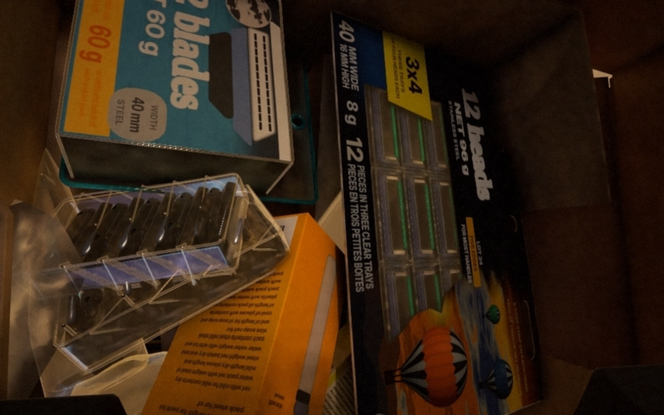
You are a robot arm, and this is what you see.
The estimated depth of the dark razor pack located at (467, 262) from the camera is 19.9 cm.
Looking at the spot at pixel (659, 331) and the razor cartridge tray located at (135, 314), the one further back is the spot at pixel (659, 331).
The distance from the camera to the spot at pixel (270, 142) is 15.0 cm.
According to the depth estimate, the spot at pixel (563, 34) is 19.7 cm from the camera.
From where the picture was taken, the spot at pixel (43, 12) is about 16.6 cm away.
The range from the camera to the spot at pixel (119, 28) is 13.8 cm.
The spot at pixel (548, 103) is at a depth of 20.8 cm.
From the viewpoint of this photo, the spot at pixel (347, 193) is 16.7 cm away.
